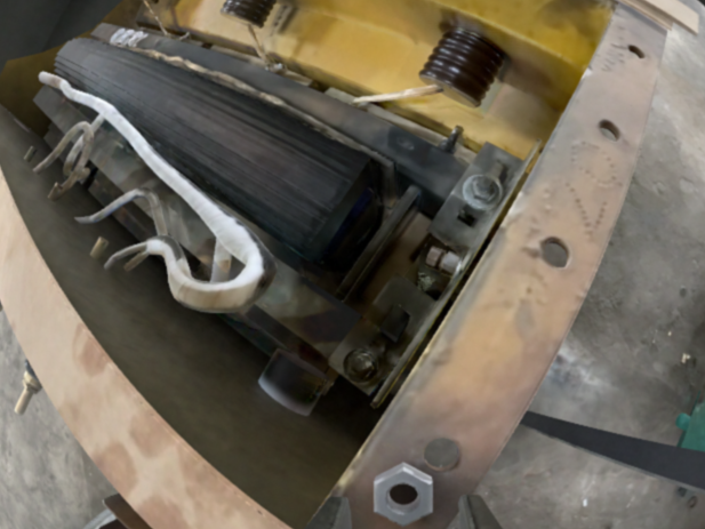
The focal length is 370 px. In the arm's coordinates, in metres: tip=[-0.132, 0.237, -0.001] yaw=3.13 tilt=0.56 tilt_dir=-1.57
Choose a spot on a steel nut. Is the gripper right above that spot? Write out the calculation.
Steel nut: at (385, 482)
Going straight down, the gripper lands at: (405, 488)
Gap right in the image ≈ -0.006 m
Gap up in the image ≈ 0.005 m
Image right, in the arm's axes = (cos(yaw), sin(yaw)) = (cos(3.13), sin(3.13)) = (-1.000, 0.012)
Image up, in the arm's axes = (-sin(yaw), cos(yaw)) = (-0.012, -1.000)
Move = gap right × image right + gap up × image up = -0.006 × (-1.000, 0.012) + 0.005 × (-0.012, -1.000) = (0.006, -0.005) m
New position = tip + move = (-0.132, 0.237) + (0.006, -0.005) = (-0.126, 0.232) m
Distance to move = √(0.006² + (-0.005)²) = 0.008 m
Lined up (within 0.02 m)? 0.008 < 0.02, so yes
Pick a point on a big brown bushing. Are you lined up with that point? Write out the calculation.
Big brown bushing: at (473, 77)
Going straight down, the gripper lands at: (405, 488)
Gap right in the image ≈ 0.061 m
Gap up in the image ≈ 0.299 m
Image right, in the arm's axes = (cos(yaw), sin(yaw)) = (cos(3.13), sin(3.13)) = (-1.000, 0.012)
Image up, in the arm's axes = (-sin(yaw), cos(yaw)) = (-0.012, -1.000)
Move = gap right × image right + gap up × image up = 0.061 × (-1.000, 0.012) + 0.299 × (-0.012, -1.000) = (-0.065, -0.298) m
New position = tip + move = (-0.132, 0.237) + (-0.065, -0.298) = (-0.197, -0.061) m
Distance to move = √((-0.065)² + (-0.298)²) = 0.305 m
Lined up (within 0.02 m)? 0.305 ≥ 0.02, so no
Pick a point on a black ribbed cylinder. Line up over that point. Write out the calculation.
Black ribbed cylinder: at (293, 226)
Going straight down, the gripper lands at: (405, 488)
Gap right in the image ≈ -0.090 m
Gap up in the image ≈ 0.148 m
Image right, in the arm's axes = (cos(yaw), sin(yaw)) = (cos(3.13), sin(3.13)) = (-1.000, 0.012)
Image up, in the arm's axes = (-sin(yaw), cos(yaw)) = (-0.012, -1.000)
Move = gap right × image right + gap up × image up = -0.090 × (-1.000, 0.012) + 0.148 × (-0.012, -1.000) = (0.088, -0.149) m
New position = tip + move = (-0.132, 0.237) + (0.088, -0.149) = (-0.044, 0.088) m
Distance to move = √(0.088² + (-0.149)²) = 0.173 m
Lined up before the move (within 0.02 m)? 0.173 ≥ 0.02, so no
